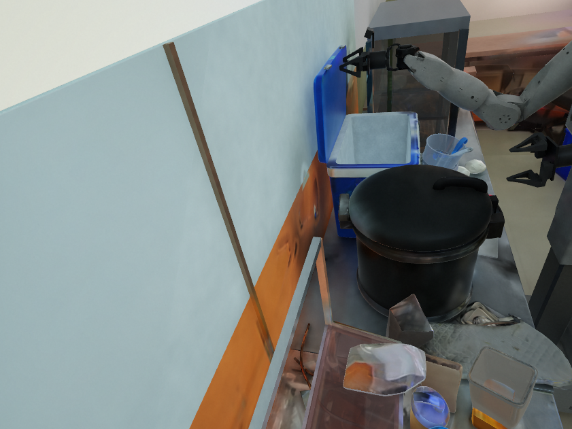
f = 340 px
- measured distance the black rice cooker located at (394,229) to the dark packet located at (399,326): 263 mm.
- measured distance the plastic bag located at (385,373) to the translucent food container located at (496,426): 336 mm.
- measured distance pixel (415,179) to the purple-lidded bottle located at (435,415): 623 mm.
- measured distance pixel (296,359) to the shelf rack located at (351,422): 374 mm.
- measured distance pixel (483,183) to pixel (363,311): 540 mm.
